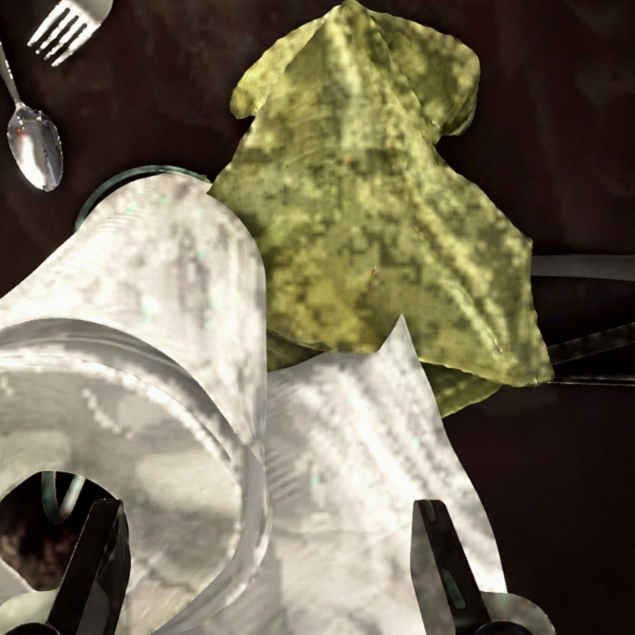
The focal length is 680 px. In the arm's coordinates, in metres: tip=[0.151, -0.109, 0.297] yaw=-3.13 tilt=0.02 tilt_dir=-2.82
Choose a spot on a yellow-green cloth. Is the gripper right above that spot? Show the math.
Yellow-green cloth: pixel (351, 144)
Going straight down, the gripper lands at: (265, 221)
Gap right in the picture ≈ 0.051 m
Gap up in the picture ≈ 0.052 m
Picture right, in the arm's axes = (cos(yaw), sin(yaw)) = (cos(-3.13), sin(-3.13)) = (-1.000, -0.012)
Picture up, in the arm's axes = (-sin(yaw), cos(yaw)) = (0.012, -1.000)
Move = gap right · picture right + gap up · picture up = 0.051 · (-1.000, -0.012) + 0.052 · (0.012, -1.000) = (-0.050, -0.053) m
New position = tip + move = (0.151, -0.109) + (-0.050, -0.053) = (0.101, -0.162) m
Length of the move = √((-0.050)² + (-0.053)²) = 0.073 m
Lined up (within 0.02 m)? 0.073 ≥ 0.02, so no
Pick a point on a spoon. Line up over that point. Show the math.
Spoon: pixel (38, 159)
Going straight down, the gripper lands at: (265, 221)
Gap right in the picture ≈ -0.153 m
Gap up in the picture ≈ 0.035 m
Picture right, in the arm's axes = (cos(yaw), sin(yaw)) = (cos(-3.13), sin(-3.13)) = (-1.000, -0.012)
Picture up, in the arm's axes = (-sin(yaw), cos(yaw)) = (0.012, -1.000)
Move = gap right · picture right + gap up · picture up = -0.153 · (-1.000, -0.012) + 0.035 · (0.012, -1.000) = (0.153, -0.033) m
New position = tip + move = (0.151, -0.109) + (0.153, -0.033) = (0.304, -0.142) m
Length of the move = √(0.153² + (-0.033)²) = 0.157 m
Already lined up (within 0.02 m)? 0.157 ≥ 0.02, so no
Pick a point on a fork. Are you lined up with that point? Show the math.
Fork: pixel (88, 2)
Going straight down, the gripper lands at: (265, 221)
Gap right in the picture ≈ -0.112 m
Gap up in the picture ≈ 0.133 m
Picture right, in the arm's axes = (cos(yaw), sin(yaw)) = (cos(-3.13), sin(-3.13)) = (-1.000, -0.012)
Picture up, in the arm's axes = (-sin(yaw), cos(yaw)) = (0.012, -1.000)
Move = gap right · picture right + gap up · picture up = -0.112 · (-1.000, -0.012) + 0.133 · (0.012, -1.000) = (0.114, -0.132) m
New position = tip + move = (0.151, -0.109) + (0.114, -0.132) = (0.265, -0.241) m
Length of the move = √(0.114² + (-0.132)²) = 0.174 m
Lined up (within 0.02 m)? 0.174 ≥ 0.02, so no
